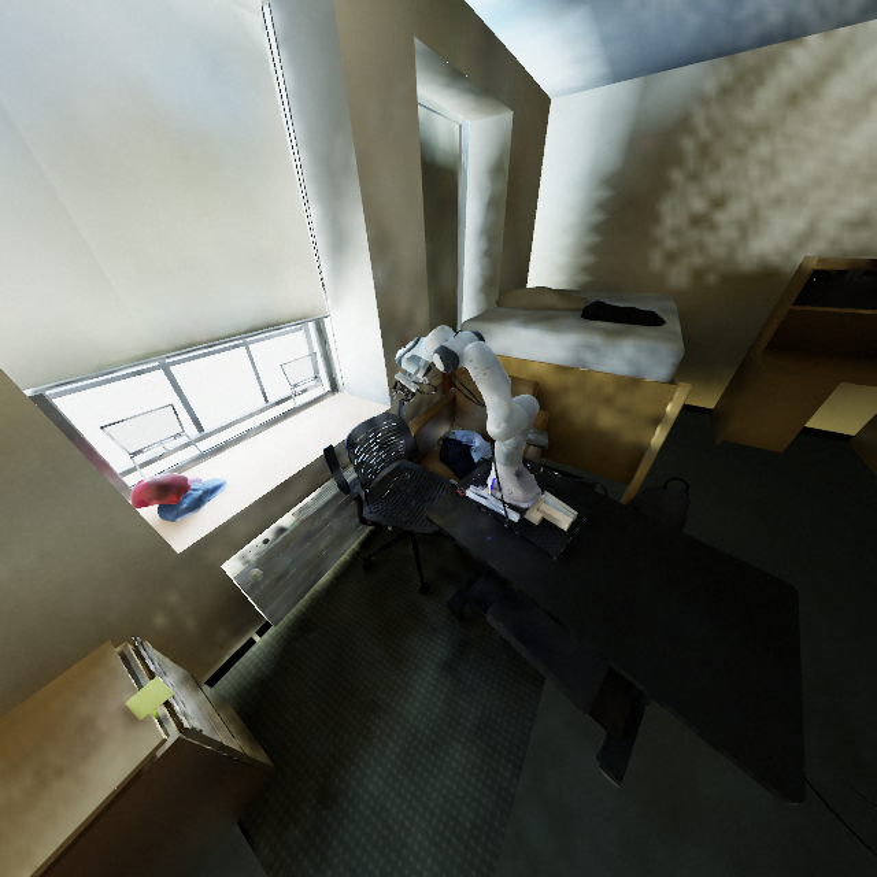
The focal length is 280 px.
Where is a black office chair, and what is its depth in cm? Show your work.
Location: (402, 502)
Edges: (369, 417), (428, 592)
Size in the image = √((428 - 369)² + (592 - 417)²) = 185 px
Actual size ≈ 105.0 cm
Depth = focal length × actual size / size in the image = 280 × 105.0 / 185 = 158.9 cm
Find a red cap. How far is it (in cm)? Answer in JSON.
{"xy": [154, 493], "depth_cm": 110.9}
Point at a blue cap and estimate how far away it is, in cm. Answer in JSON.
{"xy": [182, 506], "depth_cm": 115.8}
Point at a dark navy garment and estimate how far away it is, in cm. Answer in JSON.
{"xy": [456, 461], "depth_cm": 183.4}
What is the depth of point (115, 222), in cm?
96.0
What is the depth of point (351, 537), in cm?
173.2
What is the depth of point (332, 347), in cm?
191.3
